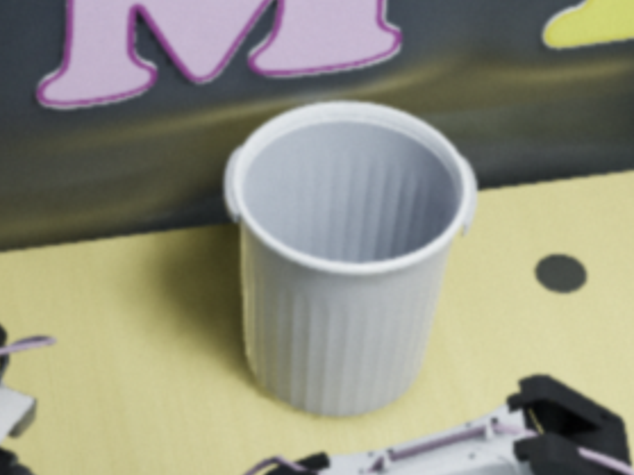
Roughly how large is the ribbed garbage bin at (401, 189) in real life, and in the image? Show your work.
Real size ≈ 32.8 cm
Opposite edges: (349, 102), (349, 415)
Size in pixels = 415 − 102 = 313 px
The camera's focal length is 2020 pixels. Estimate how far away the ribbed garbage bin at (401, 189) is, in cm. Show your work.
Distance from the camera = focal length × real size / size in pixels = 2020 × 32.8 / 313 = 211.7 cm
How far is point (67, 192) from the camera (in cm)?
218.3
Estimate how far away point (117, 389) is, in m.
2.202
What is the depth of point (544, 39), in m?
2.071
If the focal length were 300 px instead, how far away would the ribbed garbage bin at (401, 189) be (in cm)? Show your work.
Distance from the camera = focal length × real size / size in pixels = 300 × 32.8 / 313 = 31.4 cm
